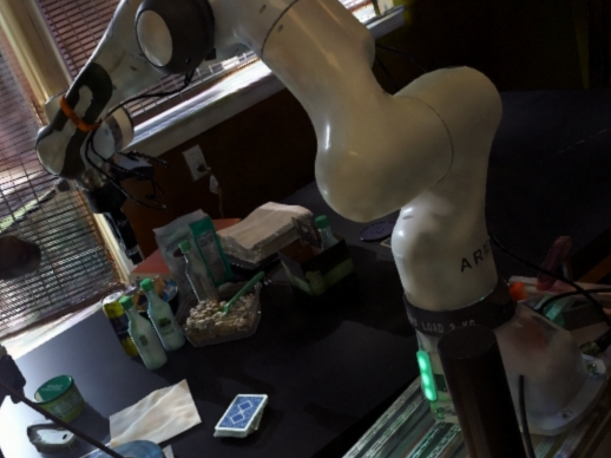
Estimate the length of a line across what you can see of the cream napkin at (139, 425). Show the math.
Real span ≈ 16.5 cm
Edge pixels: (110, 440), (192, 399)
Span in the image = √((192 - 110)² + (440 - 399)²) = 92 px
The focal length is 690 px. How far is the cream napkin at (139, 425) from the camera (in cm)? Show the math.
Depth = focal length · real span / span in the image = 690 · 16.5 / 92 = 123.8 cm
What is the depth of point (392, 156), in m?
0.693
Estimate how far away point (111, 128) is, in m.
1.195
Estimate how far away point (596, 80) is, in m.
2.177
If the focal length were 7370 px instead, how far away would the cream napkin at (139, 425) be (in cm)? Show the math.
Depth = focal length · real span / span in the image = 7370 · 16.5 / 92 = 1321.8 cm
